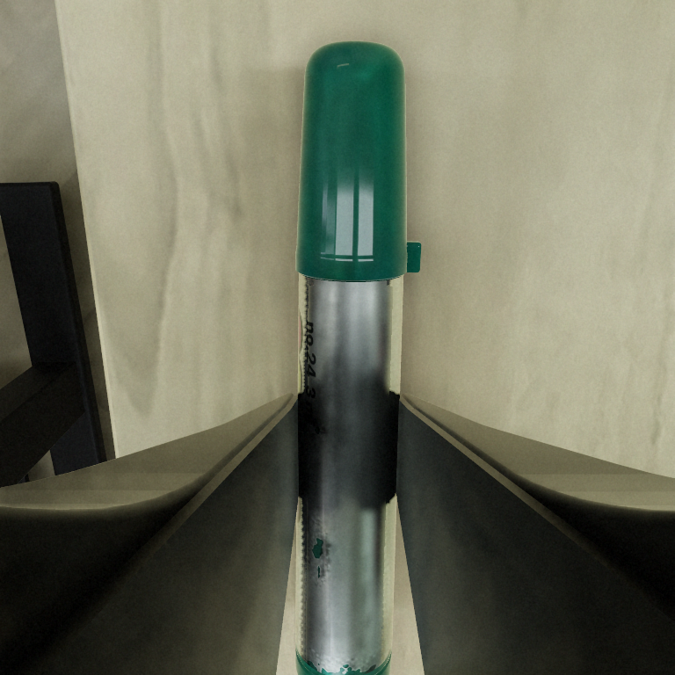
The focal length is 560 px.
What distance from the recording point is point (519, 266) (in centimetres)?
11.3

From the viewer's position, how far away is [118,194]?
0.354 ft

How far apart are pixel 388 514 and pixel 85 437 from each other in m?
0.822

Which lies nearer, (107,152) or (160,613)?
(160,613)

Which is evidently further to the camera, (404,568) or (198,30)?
(404,568)

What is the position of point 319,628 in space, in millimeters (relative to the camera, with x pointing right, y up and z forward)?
(-3, -53, 103)

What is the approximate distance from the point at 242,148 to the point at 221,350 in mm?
41

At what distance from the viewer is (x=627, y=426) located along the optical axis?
0.124 meters

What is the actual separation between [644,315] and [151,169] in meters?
0.103

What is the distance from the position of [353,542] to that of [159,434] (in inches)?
2.06

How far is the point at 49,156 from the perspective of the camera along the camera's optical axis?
76.5cm

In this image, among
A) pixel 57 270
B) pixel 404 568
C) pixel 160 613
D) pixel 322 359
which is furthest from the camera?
pixel 57 270

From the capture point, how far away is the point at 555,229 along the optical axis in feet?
0.362

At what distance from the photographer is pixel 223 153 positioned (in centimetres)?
10.6

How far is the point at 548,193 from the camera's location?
10.8 centimetres

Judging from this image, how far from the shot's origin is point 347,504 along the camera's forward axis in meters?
0.094

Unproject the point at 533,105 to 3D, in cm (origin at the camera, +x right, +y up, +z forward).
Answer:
(3.6, 4.3, 10.3)
